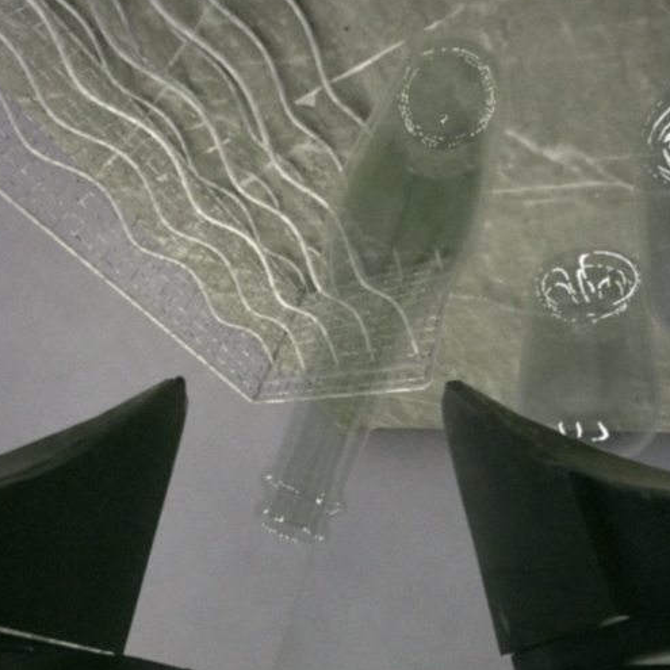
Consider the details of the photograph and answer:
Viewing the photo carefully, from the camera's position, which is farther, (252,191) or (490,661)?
(490,661)

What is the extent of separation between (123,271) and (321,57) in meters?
0.341

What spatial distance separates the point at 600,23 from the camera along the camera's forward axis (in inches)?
10.24

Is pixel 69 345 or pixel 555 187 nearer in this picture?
pixel 555 187

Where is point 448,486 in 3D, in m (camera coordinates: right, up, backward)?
(0.172, -0.229, -0.680)

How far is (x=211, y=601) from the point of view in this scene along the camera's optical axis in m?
0.580

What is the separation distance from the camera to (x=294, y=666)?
2.058ft

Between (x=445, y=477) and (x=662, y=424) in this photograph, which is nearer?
(x=662, y=424)

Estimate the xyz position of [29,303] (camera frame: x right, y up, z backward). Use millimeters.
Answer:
(-308, 31, -457)

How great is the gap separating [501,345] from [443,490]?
286 mm

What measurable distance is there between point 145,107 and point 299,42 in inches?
6.63

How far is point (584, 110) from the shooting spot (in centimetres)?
29.7

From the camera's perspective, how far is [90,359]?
498 millimetres

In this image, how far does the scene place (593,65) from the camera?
277 mm

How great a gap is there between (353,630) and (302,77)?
26.02 inches

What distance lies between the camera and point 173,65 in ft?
1.203

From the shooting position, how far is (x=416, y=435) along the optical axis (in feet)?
2.532

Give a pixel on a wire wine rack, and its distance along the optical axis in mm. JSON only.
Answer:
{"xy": [95, 8], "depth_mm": 229}
